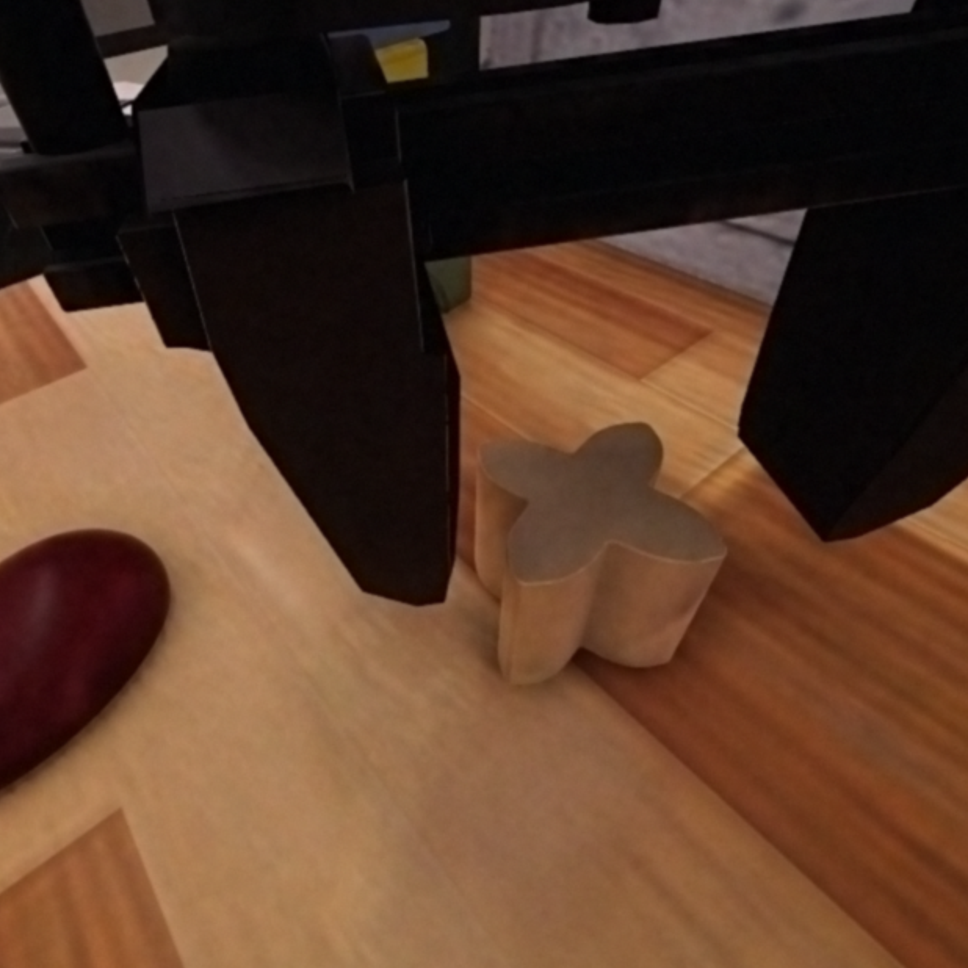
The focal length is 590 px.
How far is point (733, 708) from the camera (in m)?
0.079
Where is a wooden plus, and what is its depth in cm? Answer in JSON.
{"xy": [633, 545], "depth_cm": 6.7}
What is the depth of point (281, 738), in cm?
8.1
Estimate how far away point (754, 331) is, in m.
0.137
